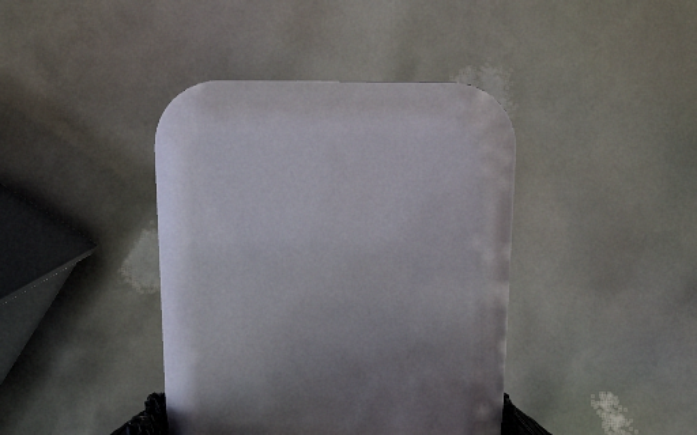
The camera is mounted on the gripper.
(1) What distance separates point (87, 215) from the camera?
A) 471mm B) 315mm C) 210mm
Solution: C) 210mm
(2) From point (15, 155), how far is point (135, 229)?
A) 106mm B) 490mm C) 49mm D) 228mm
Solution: C) 49mm
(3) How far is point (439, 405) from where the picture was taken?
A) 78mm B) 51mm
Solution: A) 78mm
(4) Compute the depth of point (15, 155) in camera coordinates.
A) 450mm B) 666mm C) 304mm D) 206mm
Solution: D) 206mm
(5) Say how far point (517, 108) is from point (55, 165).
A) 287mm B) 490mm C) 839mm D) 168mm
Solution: D) 168mm
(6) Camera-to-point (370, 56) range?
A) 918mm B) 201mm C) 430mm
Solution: B) 201mm
